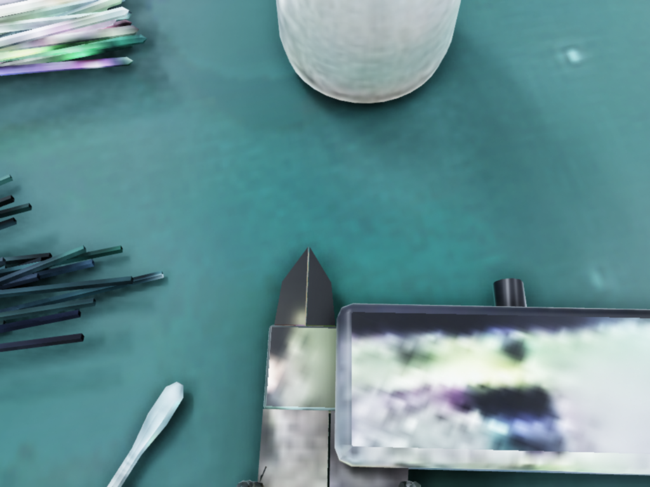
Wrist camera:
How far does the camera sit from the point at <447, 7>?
I'd say 11.3 cm.
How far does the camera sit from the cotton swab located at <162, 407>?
I'd say 10.4 cm.
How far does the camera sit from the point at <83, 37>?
I'd say 12.7 cm.
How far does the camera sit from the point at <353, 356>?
I'd say 9.1 cm.
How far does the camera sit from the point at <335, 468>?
I'd say 9.0 cm.
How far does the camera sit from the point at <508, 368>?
I'd say 9.0 cm.
